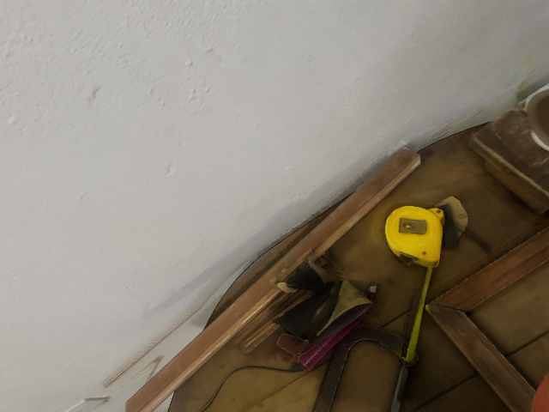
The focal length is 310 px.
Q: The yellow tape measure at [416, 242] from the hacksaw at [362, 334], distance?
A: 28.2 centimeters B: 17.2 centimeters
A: B: 17.2 centimeters
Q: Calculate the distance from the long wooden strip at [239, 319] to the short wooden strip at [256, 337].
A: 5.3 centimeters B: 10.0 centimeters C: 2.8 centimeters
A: A: 5.3 centimeters
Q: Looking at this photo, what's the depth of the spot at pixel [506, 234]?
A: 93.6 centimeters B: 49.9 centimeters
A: B: 49.9 centimeters
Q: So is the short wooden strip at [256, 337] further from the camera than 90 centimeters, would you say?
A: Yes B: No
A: B: No
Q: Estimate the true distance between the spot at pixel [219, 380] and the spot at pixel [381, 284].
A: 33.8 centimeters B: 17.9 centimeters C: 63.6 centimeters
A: A: 33.8 centimeters
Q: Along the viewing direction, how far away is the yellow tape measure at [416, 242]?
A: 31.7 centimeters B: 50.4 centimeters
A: B: 50.4 centimeters
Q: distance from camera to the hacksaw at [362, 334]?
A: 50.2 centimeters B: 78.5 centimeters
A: A: 50.2 centimeters
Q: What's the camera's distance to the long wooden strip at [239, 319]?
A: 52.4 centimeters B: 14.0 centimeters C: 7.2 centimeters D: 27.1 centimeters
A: A: 52.4 centimeters
